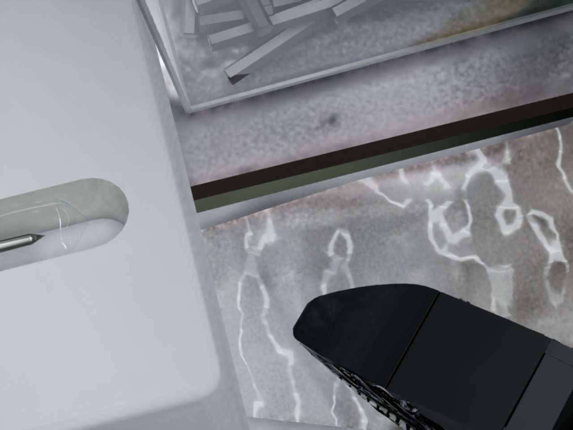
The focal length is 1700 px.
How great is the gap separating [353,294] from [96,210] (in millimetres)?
82

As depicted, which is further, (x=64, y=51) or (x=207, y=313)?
(x=64, y=51)

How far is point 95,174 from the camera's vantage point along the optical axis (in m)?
0.45

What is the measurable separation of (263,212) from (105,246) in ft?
0.51

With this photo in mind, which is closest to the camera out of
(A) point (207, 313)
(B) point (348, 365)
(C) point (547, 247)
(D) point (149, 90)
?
(B) point (348, 365)

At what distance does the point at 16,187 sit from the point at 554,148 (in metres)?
0.21

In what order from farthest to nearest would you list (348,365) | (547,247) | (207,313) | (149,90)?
(547,247) → (149,90) → (207,313) → (348,365)

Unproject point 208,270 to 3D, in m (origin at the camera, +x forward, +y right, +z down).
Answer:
(0.527, -0.024, 0.017)

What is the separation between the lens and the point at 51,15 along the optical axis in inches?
18.48

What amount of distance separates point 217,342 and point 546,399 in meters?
0.10

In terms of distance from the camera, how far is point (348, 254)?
0.58 m

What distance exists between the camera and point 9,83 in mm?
461

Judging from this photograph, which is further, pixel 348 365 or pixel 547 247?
pixel 547 247

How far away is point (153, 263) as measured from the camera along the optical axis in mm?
434

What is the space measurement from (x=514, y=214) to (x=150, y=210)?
0.577 feet

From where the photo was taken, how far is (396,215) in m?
0.58

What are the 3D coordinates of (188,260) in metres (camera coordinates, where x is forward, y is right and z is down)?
(0.435, -0.025, 0.012)

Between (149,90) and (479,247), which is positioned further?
(479,247)

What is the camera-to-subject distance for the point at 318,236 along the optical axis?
0.58m

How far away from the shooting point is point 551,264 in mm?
573

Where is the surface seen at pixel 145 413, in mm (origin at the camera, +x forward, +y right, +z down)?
(419, -35, 49)

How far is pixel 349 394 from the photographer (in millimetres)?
581

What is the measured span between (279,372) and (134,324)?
0.16m
